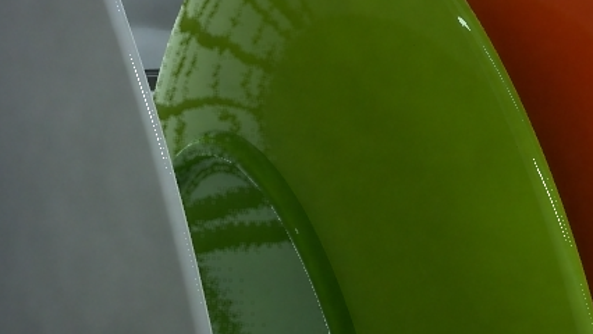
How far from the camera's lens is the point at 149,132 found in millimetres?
335

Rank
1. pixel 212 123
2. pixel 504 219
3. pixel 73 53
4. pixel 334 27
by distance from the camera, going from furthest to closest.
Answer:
1. pixel 212 123
2. pixel 334 27
3. pixel 504 219
4. pixel 73 53

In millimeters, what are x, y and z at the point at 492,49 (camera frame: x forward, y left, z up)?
(401, -23, 14)

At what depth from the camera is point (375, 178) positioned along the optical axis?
0.407 metres

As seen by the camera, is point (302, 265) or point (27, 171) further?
point (302, 265)

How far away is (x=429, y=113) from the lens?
402mm

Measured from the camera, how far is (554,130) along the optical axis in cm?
42.0

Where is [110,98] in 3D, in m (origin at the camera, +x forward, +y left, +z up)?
(0.338, 0.019, 0.007)

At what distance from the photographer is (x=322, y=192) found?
41.7 centimetres

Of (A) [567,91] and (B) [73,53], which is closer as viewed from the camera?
(B) [73,53]

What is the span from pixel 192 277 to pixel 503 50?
11.1cm

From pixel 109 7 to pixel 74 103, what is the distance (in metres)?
0.010

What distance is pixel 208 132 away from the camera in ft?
1.480

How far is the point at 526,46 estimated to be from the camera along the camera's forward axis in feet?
1.406

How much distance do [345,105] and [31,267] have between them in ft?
0.252

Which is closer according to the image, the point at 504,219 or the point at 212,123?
the point at 504,219

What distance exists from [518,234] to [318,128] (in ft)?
0.125

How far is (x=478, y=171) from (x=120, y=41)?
70mm

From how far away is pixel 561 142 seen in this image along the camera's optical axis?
16.49 inches

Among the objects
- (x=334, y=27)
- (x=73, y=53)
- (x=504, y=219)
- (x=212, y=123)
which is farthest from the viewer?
(x=212, y=123)

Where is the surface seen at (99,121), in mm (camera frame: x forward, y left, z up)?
(339, 20, 5)

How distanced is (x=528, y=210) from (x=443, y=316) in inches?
0.67

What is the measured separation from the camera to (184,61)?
46.3 cm
